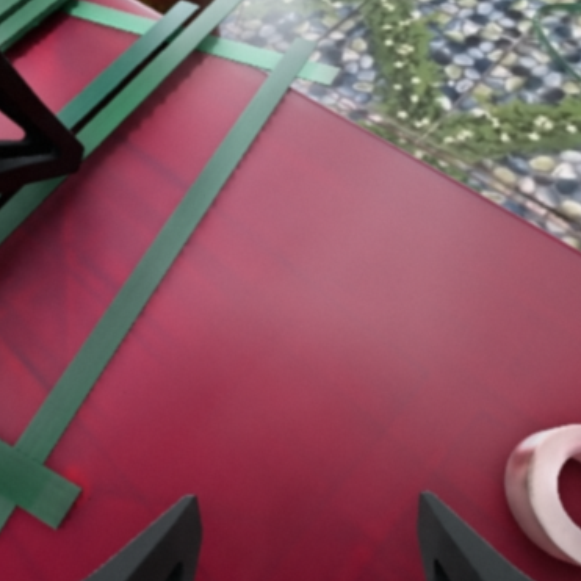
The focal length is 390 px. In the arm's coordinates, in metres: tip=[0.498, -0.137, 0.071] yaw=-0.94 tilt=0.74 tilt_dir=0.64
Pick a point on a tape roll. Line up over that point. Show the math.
Tape roll: pixel (530, 473)
Where the gripper would land: (312, 503)
Gap right in the image: about 0.072 m
Gap up in the image: about 0.009 m
Image right, in the arm's axes = (cos(yaw), sin(yaw)) = (cos(-0.94), sin(-0.94)) = (0.590, -0.808)
Image up, in the arm's axes = (-sin(yaw), cos(yaw)) = (0.808, 0.590)
Move = gap right * image right + gap up * image up = 0.072 * (0.590, -0.808) + 0.009 * (0.808, 0.590) = (0.050, -0.053) m
New position = tip + move = (0.498, -0.137) + (0.050, -0.053) = (0.548, -0.190) m
Length of the move = sqrt(0.050^2 + (-0.053)^2) = 0.073 m
Lined up to begin with (within 0.02 m)? 0.073 >= 0.02, so no
